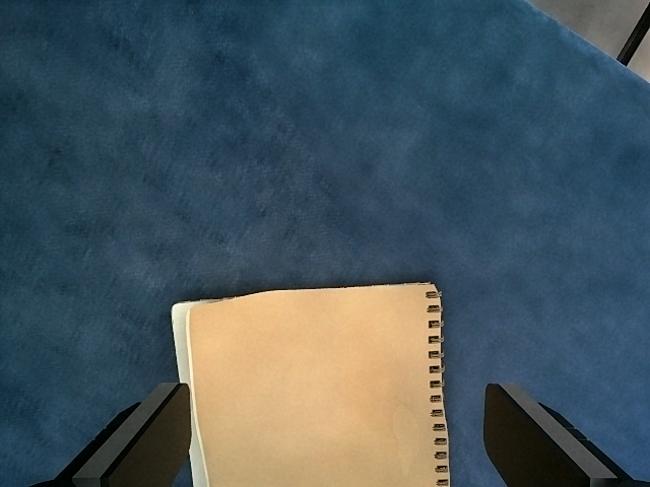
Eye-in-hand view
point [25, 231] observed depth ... 19.6 centimetres
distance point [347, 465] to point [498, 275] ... 13.7 centimetres
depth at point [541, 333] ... 20.2 centimetres
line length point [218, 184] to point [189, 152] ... 2.3 centimetres
